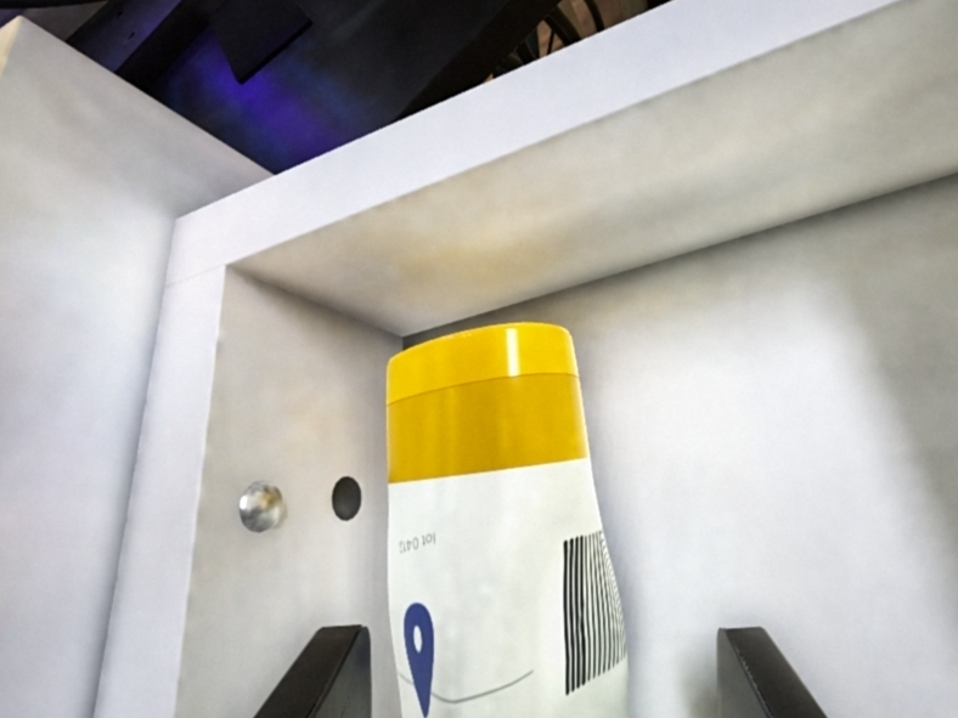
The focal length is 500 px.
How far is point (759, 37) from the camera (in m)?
0.07
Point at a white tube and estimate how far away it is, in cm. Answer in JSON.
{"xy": [457, 571], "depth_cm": 7.7}
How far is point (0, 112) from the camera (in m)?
0.08
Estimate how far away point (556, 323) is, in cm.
12.5
